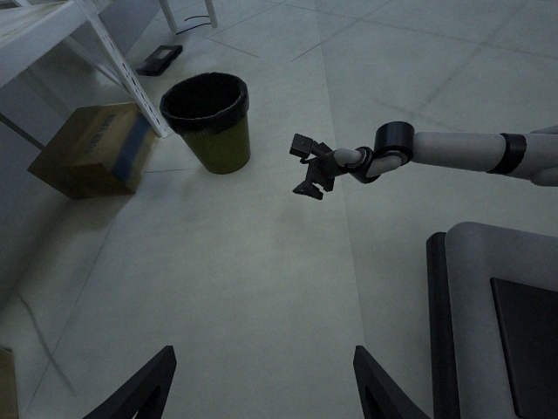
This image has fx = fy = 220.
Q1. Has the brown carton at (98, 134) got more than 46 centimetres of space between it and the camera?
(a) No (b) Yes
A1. (b)

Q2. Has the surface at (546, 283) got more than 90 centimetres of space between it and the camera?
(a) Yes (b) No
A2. (b)

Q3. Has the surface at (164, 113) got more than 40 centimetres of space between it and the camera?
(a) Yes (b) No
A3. (a)

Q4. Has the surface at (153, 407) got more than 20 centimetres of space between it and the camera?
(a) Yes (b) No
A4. (b)

